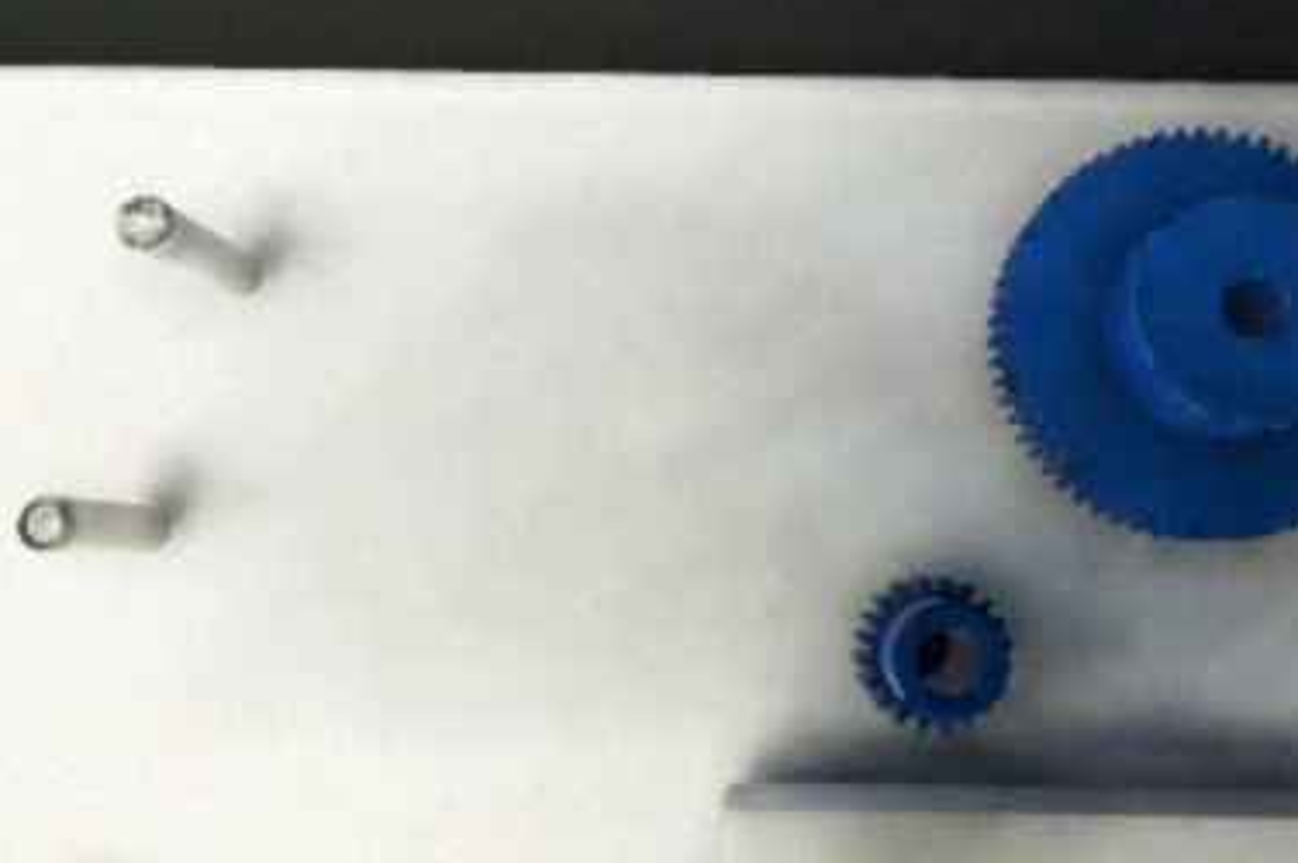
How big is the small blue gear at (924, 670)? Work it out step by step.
Real size ≈ 2.0 cm
Endpoints: (908, 721), (954, 583)
Apparent size = sqrt((954 - 908)^2 + (721 - 583)^2) = 145 px
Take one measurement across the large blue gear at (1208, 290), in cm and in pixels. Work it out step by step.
Real size ≈ 6.0 cm
Endpoints: (1208, 138), (1208, 541)
Apparent size = 541 - 138 = 403 px
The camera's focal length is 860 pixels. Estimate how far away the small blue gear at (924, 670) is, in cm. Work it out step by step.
Distance = focal length * real size / apparent size = 860 * 2.0 / 145 = 11.9 cm
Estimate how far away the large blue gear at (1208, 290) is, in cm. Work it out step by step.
Distance = focal length * real size / apparent size = 860 * 6.0 / 403 = 12.8 cm
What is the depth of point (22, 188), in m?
0.141
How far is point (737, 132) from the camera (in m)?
0.142
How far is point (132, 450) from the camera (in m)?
0.135
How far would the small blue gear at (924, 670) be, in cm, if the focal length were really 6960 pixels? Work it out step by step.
Distance = focal length * real size / apparent size = 6960 * 2.0 / 145 = 96.0 cm
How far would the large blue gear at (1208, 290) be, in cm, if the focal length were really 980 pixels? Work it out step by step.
Distance = focal length * real size / apparent size = 980 * 6.0 / 403 = 14.6 cm
